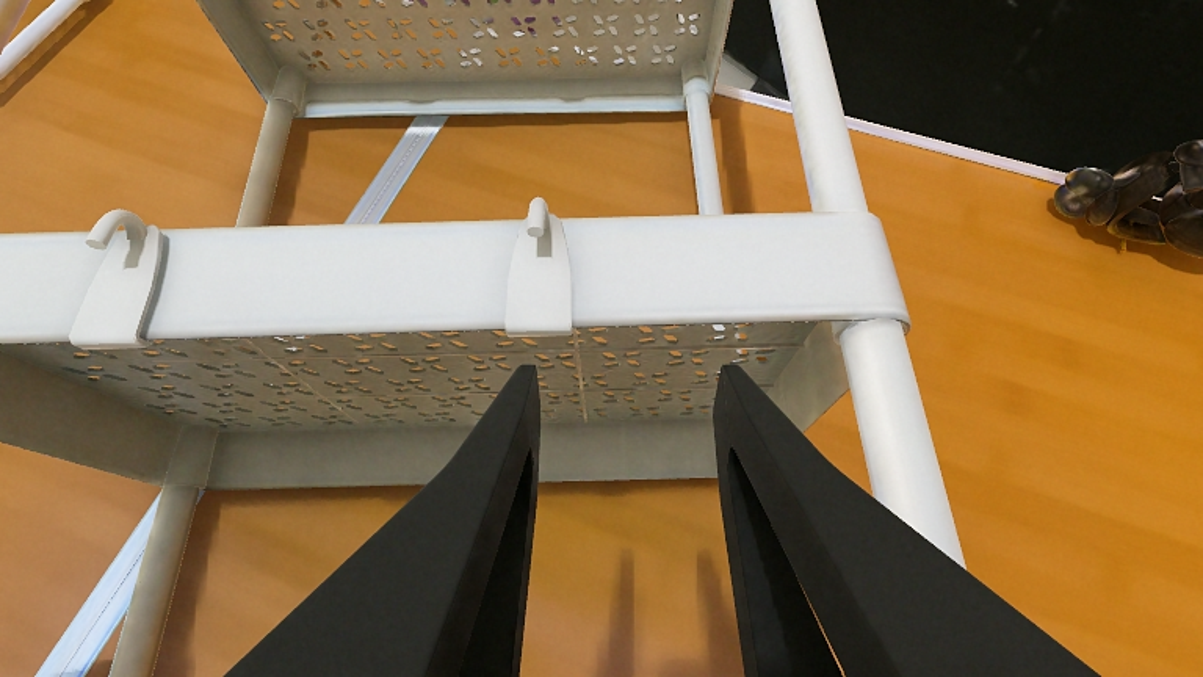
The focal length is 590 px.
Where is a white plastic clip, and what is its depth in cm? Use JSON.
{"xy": [542, 287], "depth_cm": 15.3}
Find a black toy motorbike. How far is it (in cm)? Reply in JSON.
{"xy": [1105, 191], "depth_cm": 37.2}
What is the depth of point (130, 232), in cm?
15.8
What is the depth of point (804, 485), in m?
0.073
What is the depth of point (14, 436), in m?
0.233
